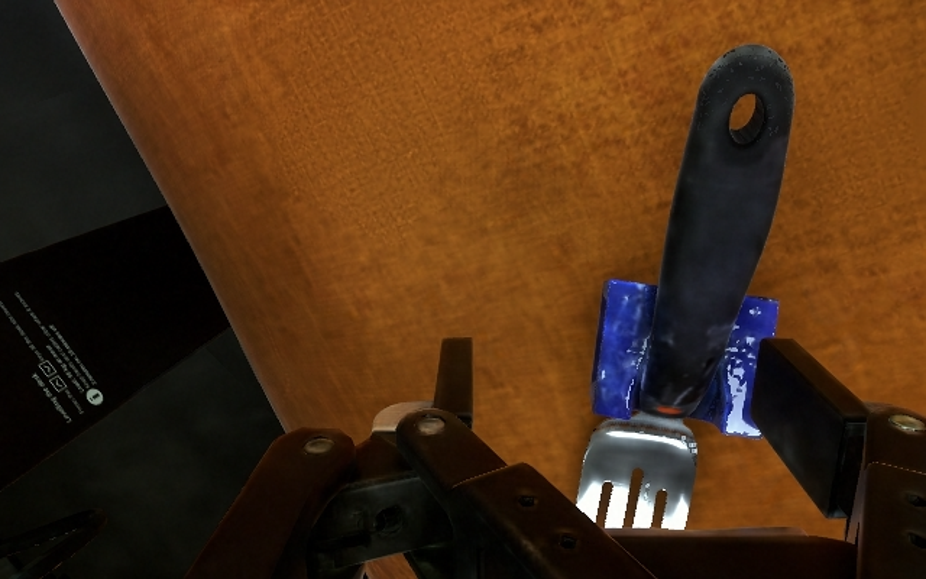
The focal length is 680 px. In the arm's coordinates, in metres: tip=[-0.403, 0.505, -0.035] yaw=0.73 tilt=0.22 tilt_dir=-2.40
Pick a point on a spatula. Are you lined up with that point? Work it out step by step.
Spatula: at (672, 348)
Going straight down, the gripper lands at: (610, 306)
Gap right in the image ≈ 0.018 m
Gap up in the image ≈ -0.008 m
Image right, in the arm's axes = (cos(yaw), sin(yaw)) = (cos(0.73), sin(0.73)) = (0.745, 0.667)
Image up, in the arm's axes = (-sin(yaw), cos(yaw)) = (-0.667, 0.745)
Move = gap right * image right + gap up * image up = 0.018 * (0.745, 0.667) + (-0.008) * (-0.667, 0.745) = (0.019, 0.006) m
New position = tip + move = (-0.403, 0.505) + (0.019, 0.006) = (-0.384, 0.511) m
Length of the move = sqrt(0.019^2 + 0.006^2) = 0.01992 m
Lined up (within 0.02 m)? 0.01992 < 0.02, so yes
